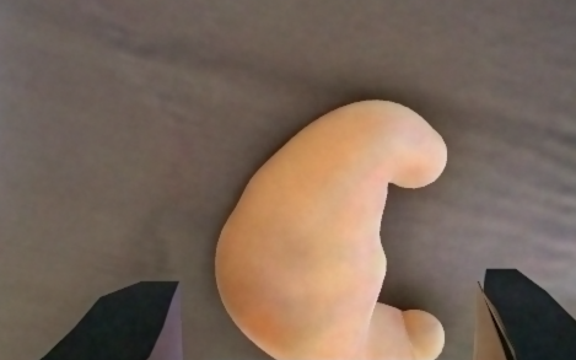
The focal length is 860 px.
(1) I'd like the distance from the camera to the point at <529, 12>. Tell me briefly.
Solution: Approximately 6.5 inches.
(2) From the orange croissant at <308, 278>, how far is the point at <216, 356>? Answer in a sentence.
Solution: My estimate is 1.9 inches.
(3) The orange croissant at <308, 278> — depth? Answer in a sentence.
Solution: The depth is 6.4 inches.
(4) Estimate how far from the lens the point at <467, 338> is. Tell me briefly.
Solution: Roughly 7.7 inches.
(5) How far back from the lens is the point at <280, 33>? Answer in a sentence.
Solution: I'd estimate 6.6 inches.
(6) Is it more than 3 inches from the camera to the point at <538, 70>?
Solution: Yes
